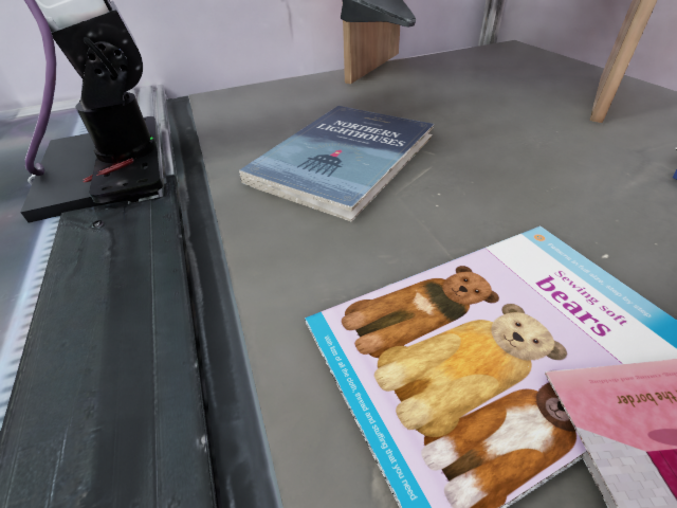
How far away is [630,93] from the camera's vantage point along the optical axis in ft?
1.876

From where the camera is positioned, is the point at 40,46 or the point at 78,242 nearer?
the point at 78,242

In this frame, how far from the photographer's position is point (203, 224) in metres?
0.392

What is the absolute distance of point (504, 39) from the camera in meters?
0.861

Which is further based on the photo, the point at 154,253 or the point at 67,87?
the point at 67,87

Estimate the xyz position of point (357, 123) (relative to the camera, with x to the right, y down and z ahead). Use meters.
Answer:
(0.025, -0.173, 0.493)

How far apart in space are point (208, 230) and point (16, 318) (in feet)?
0.551

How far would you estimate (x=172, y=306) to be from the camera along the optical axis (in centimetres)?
29.2

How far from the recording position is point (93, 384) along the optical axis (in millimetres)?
243

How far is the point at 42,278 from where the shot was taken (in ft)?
1.051

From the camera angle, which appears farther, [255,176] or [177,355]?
[255,176]

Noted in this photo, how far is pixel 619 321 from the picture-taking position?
258 mm

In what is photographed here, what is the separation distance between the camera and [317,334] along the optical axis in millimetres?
261

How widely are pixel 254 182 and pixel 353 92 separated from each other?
0.312 m

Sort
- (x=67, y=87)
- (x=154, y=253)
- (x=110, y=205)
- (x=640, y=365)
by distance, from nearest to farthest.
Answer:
(x=640, y=365) → (x=154, y=253) → (x=110, y=205) → (x=67, y=87)

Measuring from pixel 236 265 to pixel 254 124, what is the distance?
300 millimetres

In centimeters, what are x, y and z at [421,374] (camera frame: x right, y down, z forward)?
(5.3, 7.6, 23.6)

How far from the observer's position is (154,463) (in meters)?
0.207

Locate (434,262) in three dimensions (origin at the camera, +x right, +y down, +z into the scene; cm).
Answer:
(8.2, 0.8, 31.7)

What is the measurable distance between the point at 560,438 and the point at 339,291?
0.554 ft

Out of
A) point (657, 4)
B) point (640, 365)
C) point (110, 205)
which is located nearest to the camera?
point (640, 365)

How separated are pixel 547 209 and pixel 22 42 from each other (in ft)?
2.630

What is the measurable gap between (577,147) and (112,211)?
1.770ft
